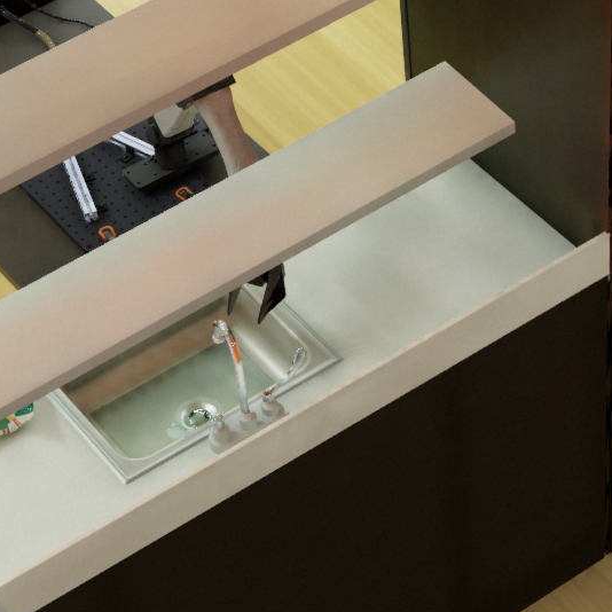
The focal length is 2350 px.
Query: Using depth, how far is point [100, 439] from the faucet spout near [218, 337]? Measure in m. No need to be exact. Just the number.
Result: 0.3
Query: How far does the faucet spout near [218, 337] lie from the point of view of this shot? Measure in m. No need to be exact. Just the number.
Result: 4.2
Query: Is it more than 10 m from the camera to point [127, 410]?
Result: no
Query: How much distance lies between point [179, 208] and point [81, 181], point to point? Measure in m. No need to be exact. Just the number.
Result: 0.8
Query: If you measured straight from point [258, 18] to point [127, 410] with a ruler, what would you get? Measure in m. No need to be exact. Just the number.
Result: 1.1
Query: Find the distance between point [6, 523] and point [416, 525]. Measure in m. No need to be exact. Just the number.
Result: 0.9
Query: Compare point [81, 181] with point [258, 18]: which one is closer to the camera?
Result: point [258, 18]
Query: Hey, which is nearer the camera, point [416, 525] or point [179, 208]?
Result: point [179, 208]
